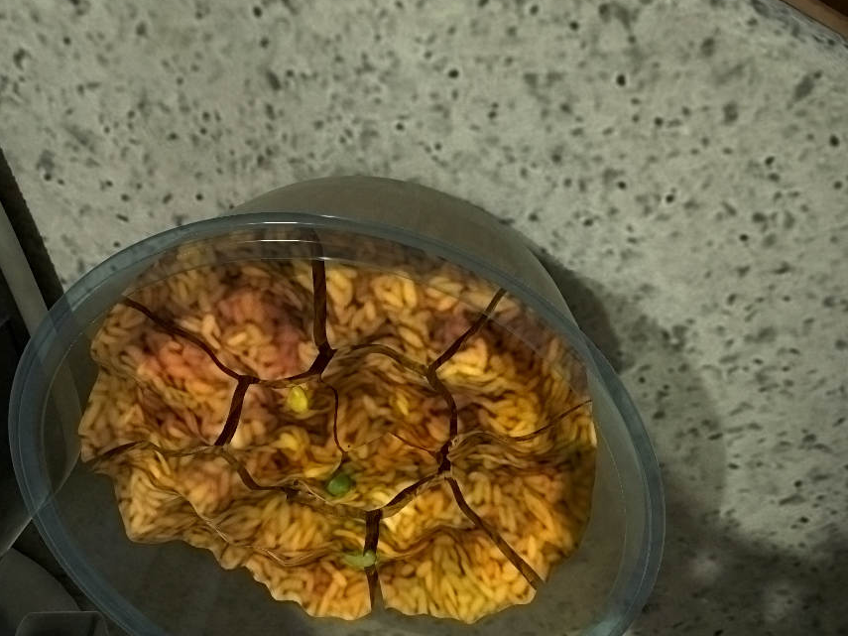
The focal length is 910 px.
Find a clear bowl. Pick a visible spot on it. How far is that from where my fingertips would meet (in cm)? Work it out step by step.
Where the fingertips would meet: pixel (477, 598), depth ≈ 9.9 cm
Clear bowl: pixel (370, 231), depth ≈ 17.8 cm
Ahead = object depth - fingertip depth = 17.8 - 9.9 = 7.9 cm
Right of the fingertips ≈ -1.5 cm
Down from the fingertips ≈ -4.4 cm
Straight-line distance = √(ahead² + right² + down²) = √(7.9² + (-1.5)² + (-4.4)²) = 9.2 cm
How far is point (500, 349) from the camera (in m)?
0.218
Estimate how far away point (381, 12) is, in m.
0.230
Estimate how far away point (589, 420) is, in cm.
24.7
